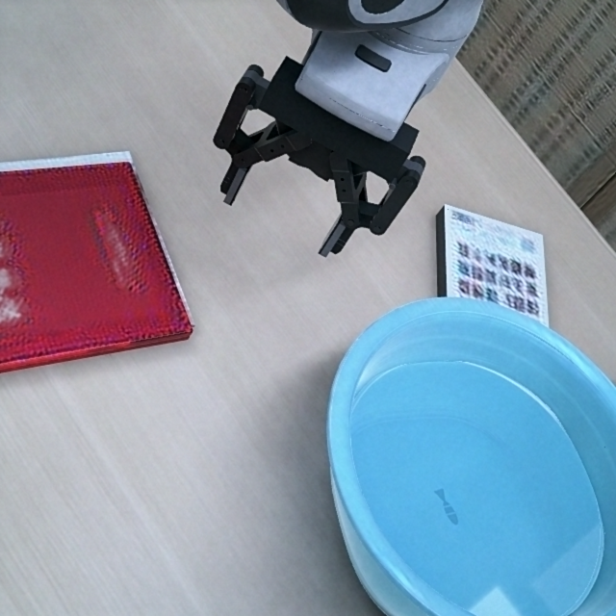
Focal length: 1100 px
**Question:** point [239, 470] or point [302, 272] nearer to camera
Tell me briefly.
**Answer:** Of the two, point [239, 470] and point [302, 272], the one nearest the camera is point [239, 470].

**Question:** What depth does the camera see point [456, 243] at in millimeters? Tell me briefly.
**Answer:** The camera sees point [456, 243] at a depth of 935 mm.

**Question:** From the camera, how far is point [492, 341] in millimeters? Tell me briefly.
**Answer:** Point [492, 341] appears at a camera distance of 814 mm.

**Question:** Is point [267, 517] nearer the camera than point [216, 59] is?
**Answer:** yes

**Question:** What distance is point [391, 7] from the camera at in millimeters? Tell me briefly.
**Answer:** The camera is separated from point [391, 7] by 555 mm.

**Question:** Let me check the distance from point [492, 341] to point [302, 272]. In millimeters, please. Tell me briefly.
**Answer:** The Euclidean distance from point [492, 341] to point [302, 272] measures 162 mm.

